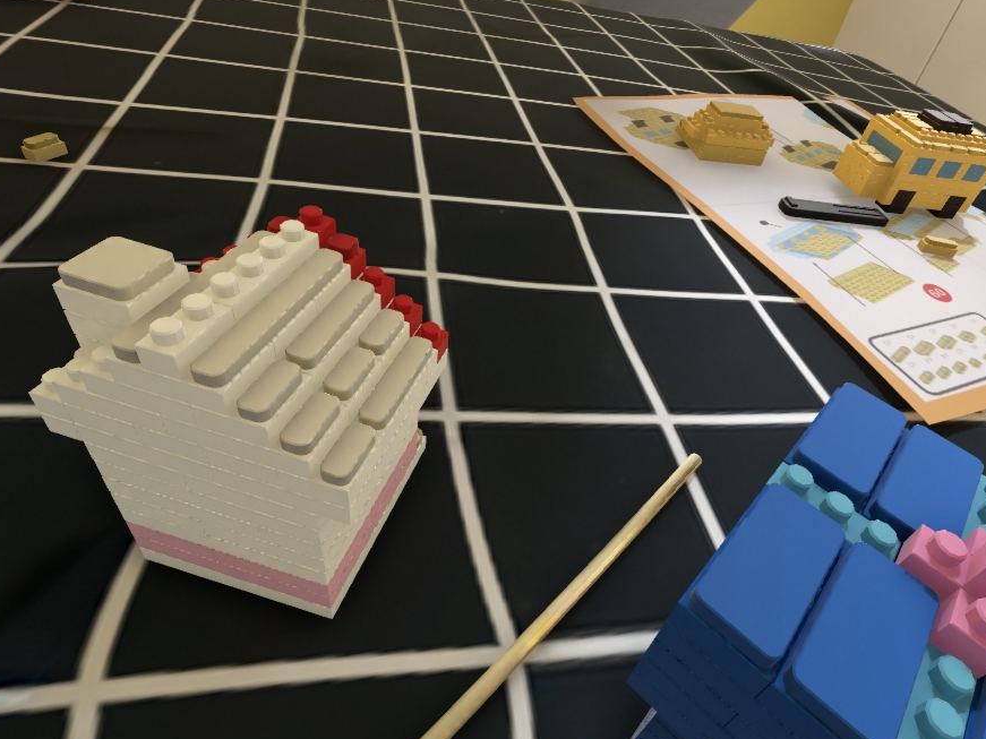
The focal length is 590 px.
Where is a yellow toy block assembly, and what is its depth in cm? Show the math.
Location: (730, 122)
Opposite edges: (683, 119), (768, 128)
Span in pixels = √((768 - 683)² + (128 - 119)²) = 85 px
True span ≈ 3.3 cm
Distance from the camera = focal length · true span / span in pixels = 590 · 3.3 / 85 = 22.9 cm
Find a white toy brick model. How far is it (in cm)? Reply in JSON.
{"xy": [200, 394], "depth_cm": 5.4}
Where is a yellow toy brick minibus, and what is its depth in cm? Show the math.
Location: (934, 179)
Opposite edges: (867, 126), (973, 200)
Span in pixels = √((973 - 867)² + (200 - 126)²) = 129 px
True span ≈ 4.9 cm
Distance from the camera = focal length · true span / span in pixels = 590 · 4.9 / 129 = 22.4 cm
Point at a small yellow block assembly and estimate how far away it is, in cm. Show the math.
Location: (730, 154)
Opposite edges: (679, 136), (760, 165)
Span in pixels = √((760 - 679)² + (165 - 136)²) = 86 px
True span ≈ 3.4 cm
Distance from the camera = focal length · true span / span in pixels = 590 · 3.4 / 86 = 23.3 cm
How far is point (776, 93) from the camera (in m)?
0.317
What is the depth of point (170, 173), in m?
0.154
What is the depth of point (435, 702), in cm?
7.5
